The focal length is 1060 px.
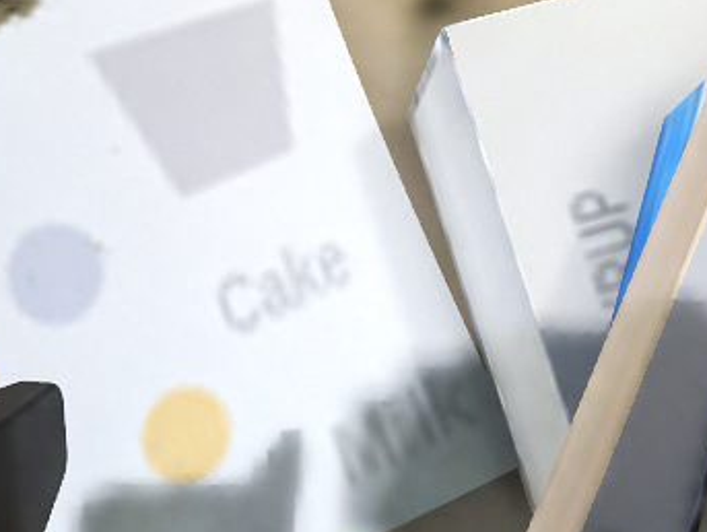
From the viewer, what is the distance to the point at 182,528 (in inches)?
9.73

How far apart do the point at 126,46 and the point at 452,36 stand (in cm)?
9.1

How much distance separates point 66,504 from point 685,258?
0.512 ft

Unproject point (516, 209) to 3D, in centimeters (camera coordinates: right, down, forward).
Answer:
(3.3, -1.1, 21.4)

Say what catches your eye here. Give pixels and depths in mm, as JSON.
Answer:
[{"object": "small white box", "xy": [670, 378], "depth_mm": 158}]

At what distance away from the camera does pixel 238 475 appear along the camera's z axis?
250mm

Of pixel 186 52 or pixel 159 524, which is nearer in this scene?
pixel 159 524

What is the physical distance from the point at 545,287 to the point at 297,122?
0.087 m

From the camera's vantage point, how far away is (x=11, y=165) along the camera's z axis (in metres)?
0.262

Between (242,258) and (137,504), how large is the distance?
0.208 feet

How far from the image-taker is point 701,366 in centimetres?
15.9

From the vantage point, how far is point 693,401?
0.157 m

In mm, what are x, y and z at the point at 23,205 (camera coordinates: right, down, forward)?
(-80, -14, 260)

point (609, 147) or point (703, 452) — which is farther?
point (609, 147)

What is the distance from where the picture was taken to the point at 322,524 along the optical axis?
9.81 inches

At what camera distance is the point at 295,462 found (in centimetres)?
25.1

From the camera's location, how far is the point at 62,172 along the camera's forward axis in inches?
10.33
